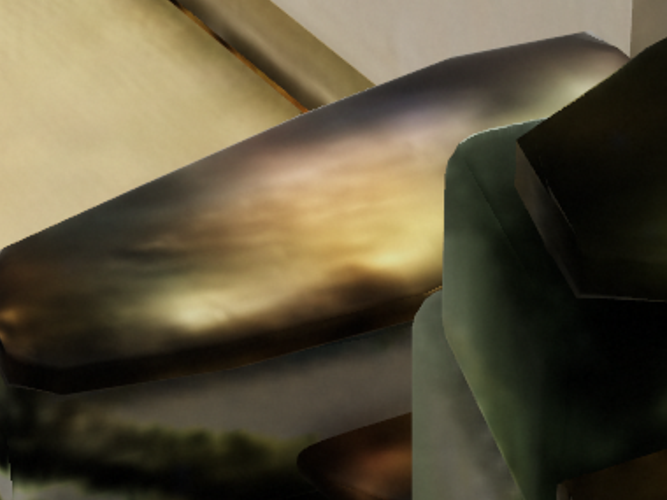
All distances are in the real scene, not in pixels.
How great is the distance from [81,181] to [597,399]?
41.9 centimetres

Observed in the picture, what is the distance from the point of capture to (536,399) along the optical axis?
22.2cm

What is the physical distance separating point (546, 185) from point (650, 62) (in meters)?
0.02

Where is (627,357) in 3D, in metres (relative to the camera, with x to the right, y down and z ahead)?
(0.022, 0.008, 0.216)

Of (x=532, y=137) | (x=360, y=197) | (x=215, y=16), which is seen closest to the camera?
(x=532, y=137)

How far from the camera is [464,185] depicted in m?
0.24

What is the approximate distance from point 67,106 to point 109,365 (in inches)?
13.14

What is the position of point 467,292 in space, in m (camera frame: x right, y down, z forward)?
(0.011, 0.003, 0.239)

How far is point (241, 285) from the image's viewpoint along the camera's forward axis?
13.41 inches

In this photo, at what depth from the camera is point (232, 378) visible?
346mm

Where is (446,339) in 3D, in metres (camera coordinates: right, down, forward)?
(0.010, 0.008, 0.256)

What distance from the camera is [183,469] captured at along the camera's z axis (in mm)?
350

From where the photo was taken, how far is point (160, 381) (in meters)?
0.34

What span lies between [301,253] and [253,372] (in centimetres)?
1.5

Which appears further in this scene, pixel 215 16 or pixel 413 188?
pixel 215 16

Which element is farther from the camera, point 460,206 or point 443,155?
point 443,155

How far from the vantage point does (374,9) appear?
55.7 cm

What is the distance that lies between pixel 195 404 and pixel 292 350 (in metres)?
0.02

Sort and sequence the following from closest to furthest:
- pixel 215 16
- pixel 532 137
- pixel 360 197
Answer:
1. pixel 532 137
2. pixel 360 197
3. pixel 215 16

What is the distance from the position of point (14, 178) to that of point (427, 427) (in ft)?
1.24

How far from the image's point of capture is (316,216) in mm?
354

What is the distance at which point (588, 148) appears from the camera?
21.9 cm

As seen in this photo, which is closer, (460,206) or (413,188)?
(460,206)
